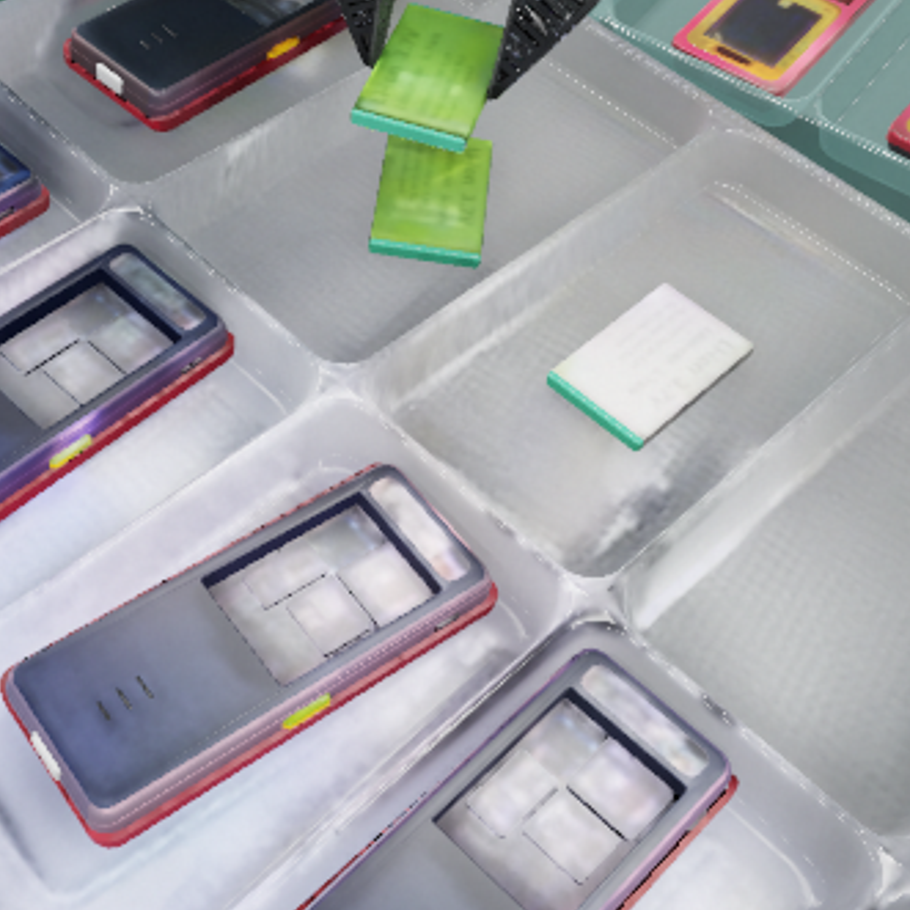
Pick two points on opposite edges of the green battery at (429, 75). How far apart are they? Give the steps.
True size ≈ 3.4 cm
Opposite edges: (377, 61), (486, 91)
Size in the image = √((486 − 377)² + (91 − 61)²) = 113 px
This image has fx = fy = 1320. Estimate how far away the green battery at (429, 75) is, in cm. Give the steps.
Distance from the camera = focal length × true size / size in the image = 1320 × 3.4 / 113 = 39.7 cm
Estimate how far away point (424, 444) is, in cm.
37.0
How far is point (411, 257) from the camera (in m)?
0.407
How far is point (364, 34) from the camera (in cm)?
39.1
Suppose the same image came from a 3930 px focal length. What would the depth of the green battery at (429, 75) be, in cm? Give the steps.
Distance from the camera = focal length × true size / size in the image = 3930 × 3.4 / 113 = 118.2 cm
